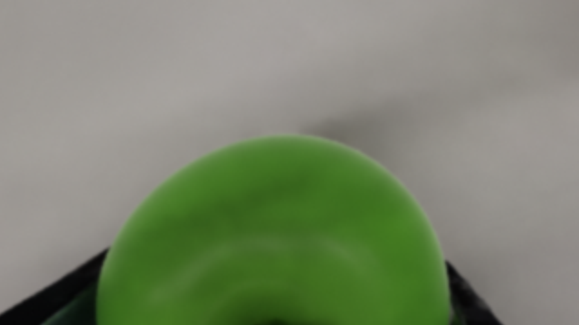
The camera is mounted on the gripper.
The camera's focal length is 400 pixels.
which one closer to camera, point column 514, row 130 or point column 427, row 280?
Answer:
point column 427, row 280
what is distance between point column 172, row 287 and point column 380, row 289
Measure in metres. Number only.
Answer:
0.036
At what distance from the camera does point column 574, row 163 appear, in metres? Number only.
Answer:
0.140
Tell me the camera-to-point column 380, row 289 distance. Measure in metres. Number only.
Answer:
0.071
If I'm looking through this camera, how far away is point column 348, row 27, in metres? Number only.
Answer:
0.149
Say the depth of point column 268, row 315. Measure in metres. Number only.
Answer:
0.081
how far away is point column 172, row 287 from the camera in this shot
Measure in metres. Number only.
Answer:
0.075
